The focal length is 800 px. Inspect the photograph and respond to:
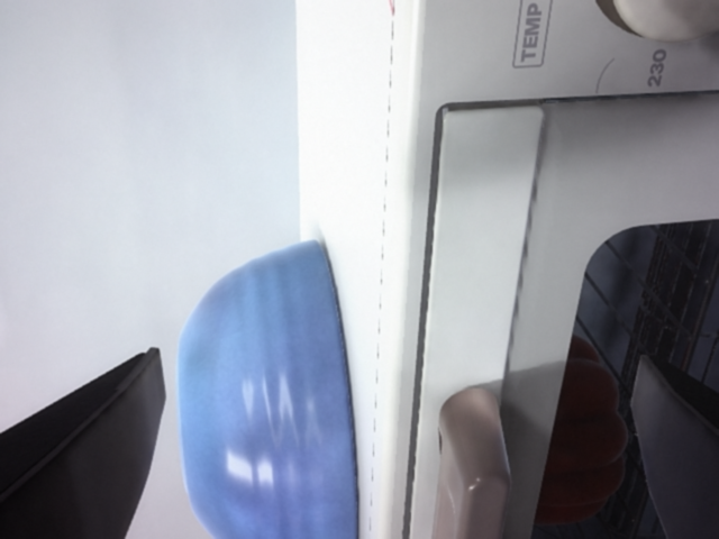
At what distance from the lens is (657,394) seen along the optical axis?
116 mm

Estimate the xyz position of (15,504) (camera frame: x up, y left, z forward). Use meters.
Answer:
(-0.025, 0.037, 0.086)

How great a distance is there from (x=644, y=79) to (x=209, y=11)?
46.6 centimetres

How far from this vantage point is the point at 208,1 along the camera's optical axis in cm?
57.2

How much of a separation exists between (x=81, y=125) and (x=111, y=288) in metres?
0.149

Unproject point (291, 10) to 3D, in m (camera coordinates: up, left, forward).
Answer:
(0.188, 0.049, 0.585)

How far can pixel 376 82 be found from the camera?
0.597 ft

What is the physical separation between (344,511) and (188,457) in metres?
0.059

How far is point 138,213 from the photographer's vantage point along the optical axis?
0.653 m

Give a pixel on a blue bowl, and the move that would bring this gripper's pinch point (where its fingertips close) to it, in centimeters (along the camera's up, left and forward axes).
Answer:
(229, 413), offset (-2.9, 4.9, 13.4)

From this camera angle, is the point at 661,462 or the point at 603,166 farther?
the point at 603,166

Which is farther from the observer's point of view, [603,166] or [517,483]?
[517,483]

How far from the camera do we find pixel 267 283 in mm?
286

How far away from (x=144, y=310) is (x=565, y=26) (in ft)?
1.971

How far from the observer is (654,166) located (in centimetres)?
18.0

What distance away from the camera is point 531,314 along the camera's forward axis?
19.6 centimetres

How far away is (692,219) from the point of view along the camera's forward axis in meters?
0.190

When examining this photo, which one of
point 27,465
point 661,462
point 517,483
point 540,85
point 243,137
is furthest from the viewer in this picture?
point 243,137
